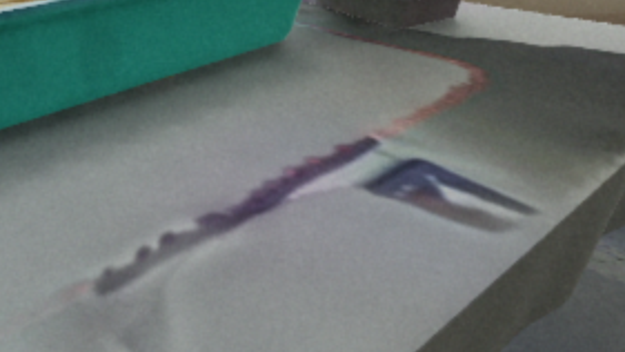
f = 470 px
Give the depth of pixel [150, 41] relative to the camera. Around 12.9 in
what depth is the container seen at [401, 7] at Around 20.1 in
Estimate how far from the lens pixel [70, 47] is. Around 10.9 in
please estimate depth for pixel [150, 14] Around 12.3 in
What's the distance from my viewpoint to pixel [252, 36]? Around 16.4 in
Please report the distance between the lens and pixel [163, 41]. Around 13.3 in
Straight-line distance, the container seen at [401, 7] to pixel [163, 41]? Around 10.6 in
Distance of pixel [65, 92] from the lens? Around 11.5 in
